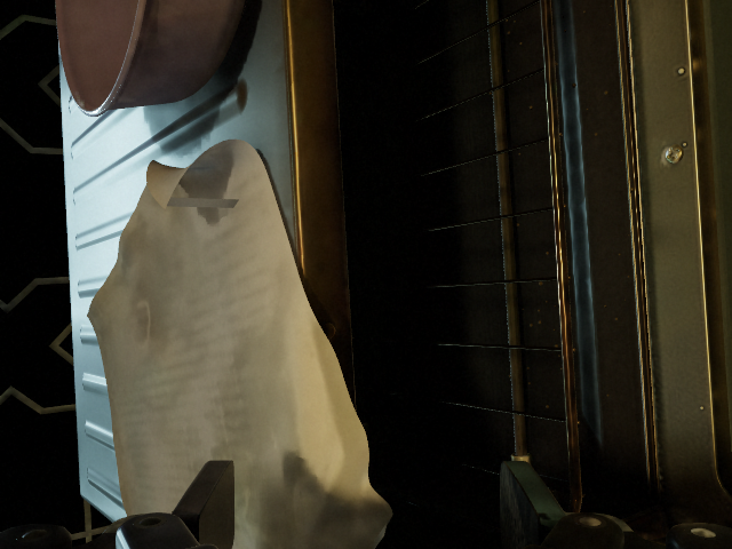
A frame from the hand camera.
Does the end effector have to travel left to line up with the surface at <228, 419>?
Yep

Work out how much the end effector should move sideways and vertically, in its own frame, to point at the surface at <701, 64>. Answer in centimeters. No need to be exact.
Move the gripper 14 cm to the right and 14 cm up.

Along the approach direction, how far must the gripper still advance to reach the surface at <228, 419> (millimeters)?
67 mm forward.

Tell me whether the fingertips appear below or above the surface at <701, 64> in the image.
The fingertips appear below the surface at <701, 64> in the image.

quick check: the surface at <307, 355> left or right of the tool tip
That's left.

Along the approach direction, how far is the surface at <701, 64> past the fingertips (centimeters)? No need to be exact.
About 12 cm.

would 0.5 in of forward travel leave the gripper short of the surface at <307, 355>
Yep

